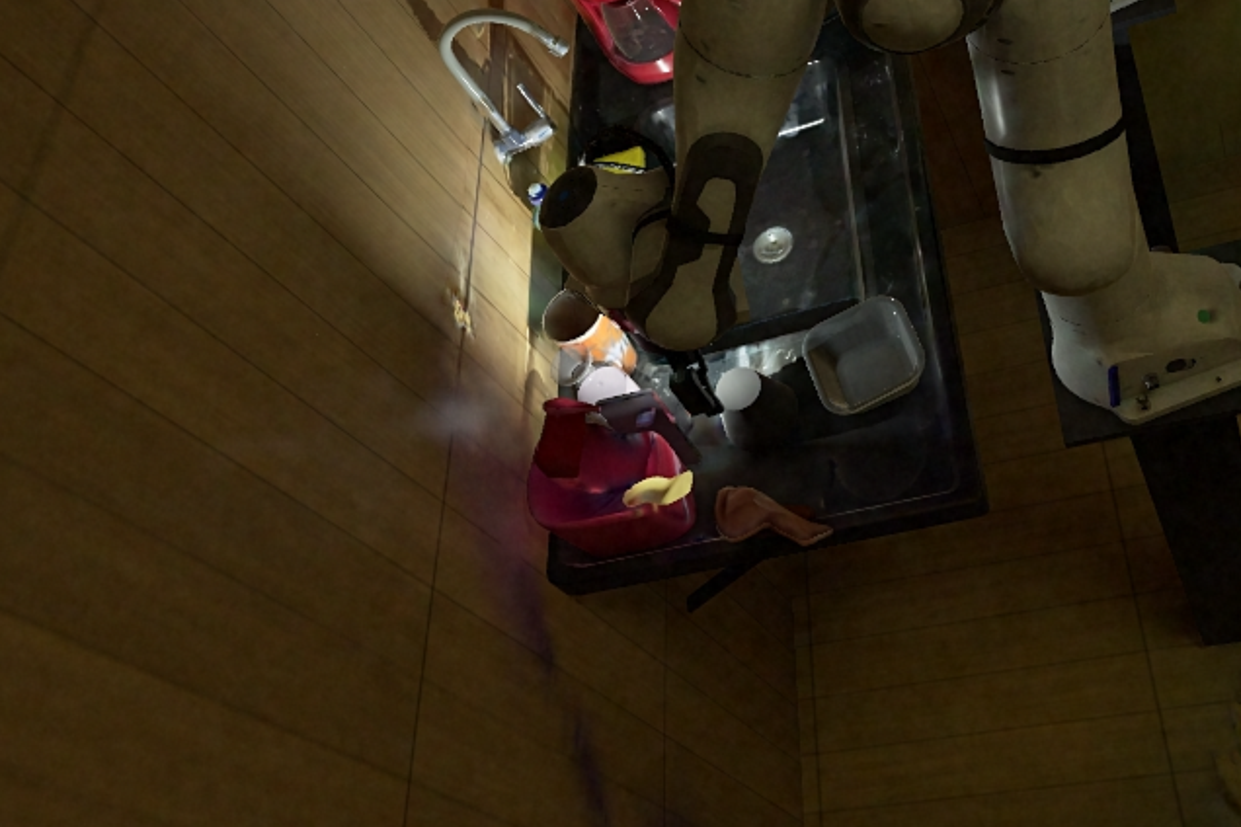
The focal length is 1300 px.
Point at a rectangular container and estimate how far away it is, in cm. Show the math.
Position in the image: (879, 336)
Opposite edges: (811, 379), (915, 333)
Apparent size = √((915 - 811)² + (379 - 333)²) = 114 px
Physical size ≈ 12.9 cm
Distance from the camera = focal length · physical size / apparent size = 1300 · 12.9 / 114 = 147.1 cm
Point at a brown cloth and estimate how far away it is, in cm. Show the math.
Position in the image: (756, 511)
Opposite edges: (714, 513), (812, 518)
Apparent size = √((812 - 714)² + (518 - 513)²) = 98 px
Physical size ≈ 10.8 cm
Distance from the camera = focal length · physical size / apparent size = 1300 · 10.8 / 98 = 143.3 cm
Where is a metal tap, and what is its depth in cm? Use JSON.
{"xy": [537, 133], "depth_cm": 165.9}
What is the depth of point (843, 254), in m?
1.773
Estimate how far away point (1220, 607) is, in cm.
186.8
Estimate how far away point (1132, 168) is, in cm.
194.4
